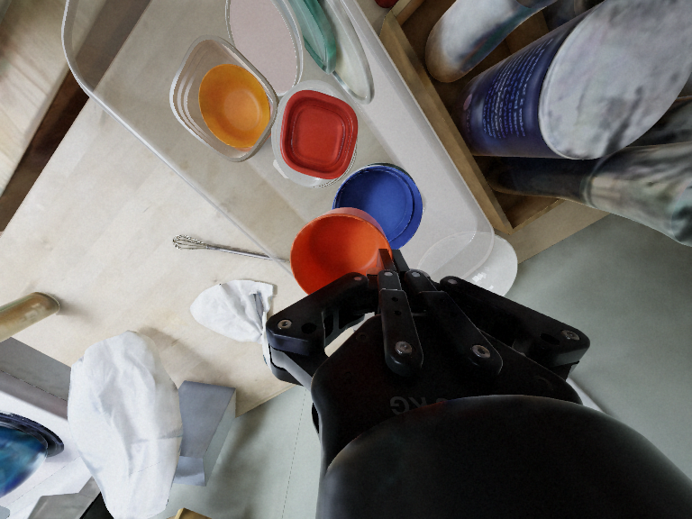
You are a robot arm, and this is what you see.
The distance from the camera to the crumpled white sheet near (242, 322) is 16 inches.
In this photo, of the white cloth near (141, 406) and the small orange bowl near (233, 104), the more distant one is the white cloth.
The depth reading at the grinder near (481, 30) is 7 inches.
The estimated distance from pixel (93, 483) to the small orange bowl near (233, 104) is 36 inches.
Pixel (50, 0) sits 10 inches from the camera.
